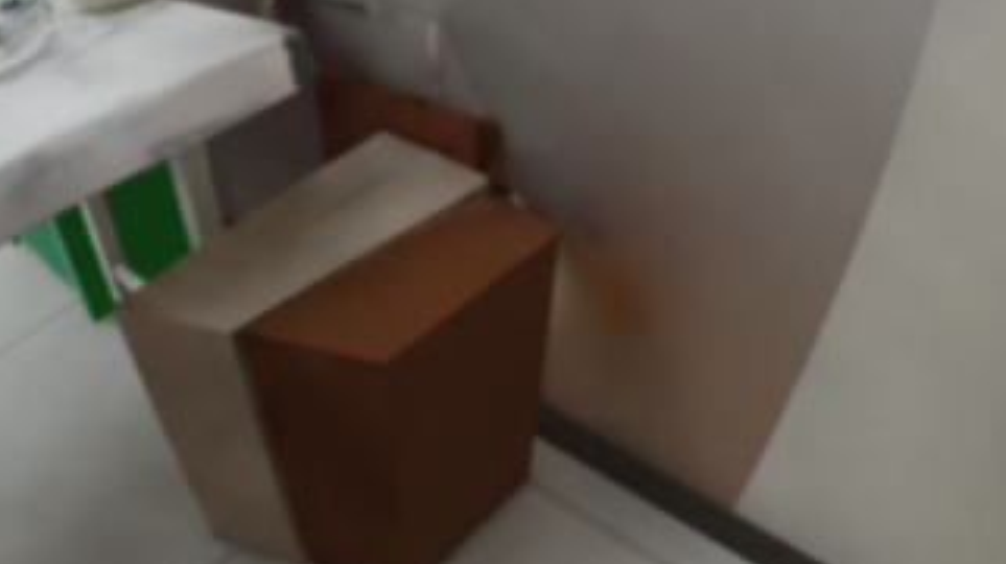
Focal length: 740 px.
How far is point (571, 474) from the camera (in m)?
1.232
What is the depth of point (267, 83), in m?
0.741
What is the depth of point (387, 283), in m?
0.807
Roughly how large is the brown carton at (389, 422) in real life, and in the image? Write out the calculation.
Physical size ≈ 40.1 cm
Endpoints: (285, 483), (548, 330)
Size in the image = √((548 - 285)² + (483 - 330)²) = 304 px
